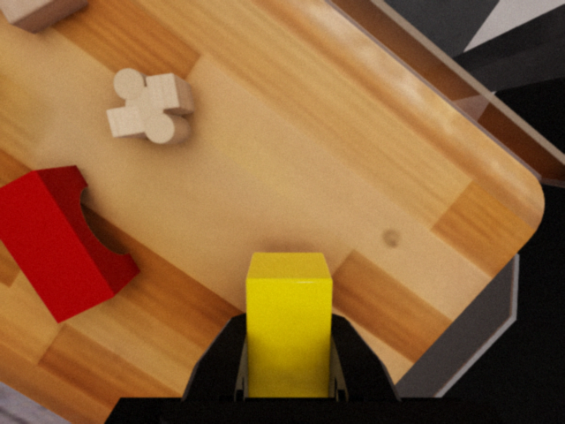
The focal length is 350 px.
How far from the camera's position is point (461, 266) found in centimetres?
17.6

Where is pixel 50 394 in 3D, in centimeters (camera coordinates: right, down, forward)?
(-12.8, 10.0, 19.2)

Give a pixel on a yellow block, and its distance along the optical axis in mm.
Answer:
(290, 344), 123 mm

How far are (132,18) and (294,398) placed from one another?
164 mm

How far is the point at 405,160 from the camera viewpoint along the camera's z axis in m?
0.17

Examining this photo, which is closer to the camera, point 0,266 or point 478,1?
point 0,266

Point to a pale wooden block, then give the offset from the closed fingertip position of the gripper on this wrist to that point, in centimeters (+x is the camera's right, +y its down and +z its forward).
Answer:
(168,94), offset (-4.6, -9.7, -0.8)

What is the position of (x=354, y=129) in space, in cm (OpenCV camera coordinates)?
(3.3, -3.8, 16.2)

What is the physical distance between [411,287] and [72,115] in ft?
0.60

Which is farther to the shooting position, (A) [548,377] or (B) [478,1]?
(B) [478,1]

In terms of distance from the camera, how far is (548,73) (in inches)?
11.88

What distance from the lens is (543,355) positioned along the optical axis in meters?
0.41

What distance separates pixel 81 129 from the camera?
0.536 ft

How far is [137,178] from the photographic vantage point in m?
0.17

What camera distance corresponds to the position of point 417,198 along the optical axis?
169mm

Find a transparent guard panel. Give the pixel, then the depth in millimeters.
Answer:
(410, 27), 129 millimeters

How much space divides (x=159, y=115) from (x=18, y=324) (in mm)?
141

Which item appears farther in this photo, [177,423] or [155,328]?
[155,328]

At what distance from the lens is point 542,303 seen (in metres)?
0.45

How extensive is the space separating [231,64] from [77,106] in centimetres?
7.4
